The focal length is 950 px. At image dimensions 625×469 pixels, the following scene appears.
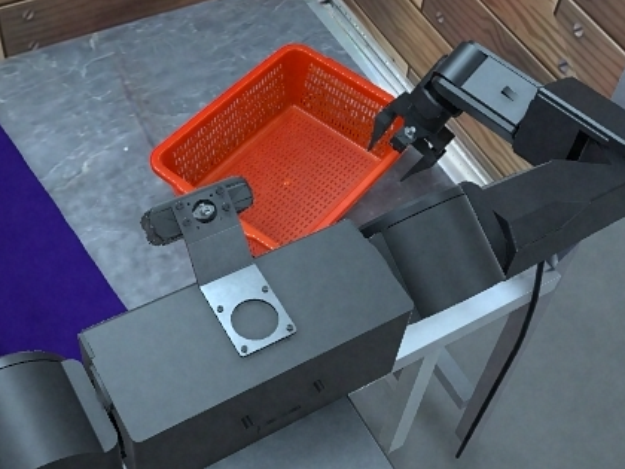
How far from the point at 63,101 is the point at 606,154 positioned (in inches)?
35.41

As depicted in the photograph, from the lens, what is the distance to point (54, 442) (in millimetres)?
723

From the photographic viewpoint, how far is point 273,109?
5.170 feet

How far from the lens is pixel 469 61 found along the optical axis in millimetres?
1250

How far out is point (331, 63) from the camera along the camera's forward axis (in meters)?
1.527

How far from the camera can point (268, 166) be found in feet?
5.003

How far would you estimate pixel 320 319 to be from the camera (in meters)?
0.802

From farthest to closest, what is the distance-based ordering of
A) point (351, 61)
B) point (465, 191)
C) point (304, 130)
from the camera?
point (351, 61) > point (304, 130) > point (465, 191)

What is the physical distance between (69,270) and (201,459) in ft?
2.064

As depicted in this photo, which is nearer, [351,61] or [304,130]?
[304,130]

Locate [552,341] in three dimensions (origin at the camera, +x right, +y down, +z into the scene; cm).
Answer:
(58.3, 26.0, 227.8)

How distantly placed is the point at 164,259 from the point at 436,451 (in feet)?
3.103

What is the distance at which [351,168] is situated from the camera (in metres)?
1.537

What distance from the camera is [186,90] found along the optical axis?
161.3cm

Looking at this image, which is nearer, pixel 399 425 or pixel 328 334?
pixel 328 334

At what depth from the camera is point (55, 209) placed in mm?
1438

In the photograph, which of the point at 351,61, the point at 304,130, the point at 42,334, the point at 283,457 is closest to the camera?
the point at 283,457

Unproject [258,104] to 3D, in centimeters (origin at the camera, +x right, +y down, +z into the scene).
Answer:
(-8.7, -20.9, 153.2)

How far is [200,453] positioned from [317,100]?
92.5cm

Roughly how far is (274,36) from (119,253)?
535 mm

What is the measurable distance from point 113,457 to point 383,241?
0.300 meters

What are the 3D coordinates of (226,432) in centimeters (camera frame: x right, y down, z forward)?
(-7.1, 16.6, 80.3)

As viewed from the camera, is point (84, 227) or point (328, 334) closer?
point (328, 334)
